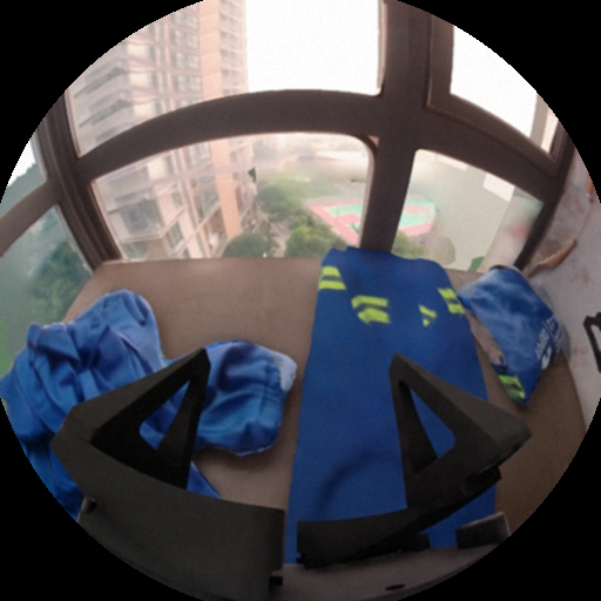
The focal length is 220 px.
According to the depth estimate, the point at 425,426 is 0.21 meters from the camera.
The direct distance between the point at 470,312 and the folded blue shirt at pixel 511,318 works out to 0.11 meters.
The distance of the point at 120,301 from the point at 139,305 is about 0.04 meters.
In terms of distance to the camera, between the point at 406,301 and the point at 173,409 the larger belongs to the point at 406,301.
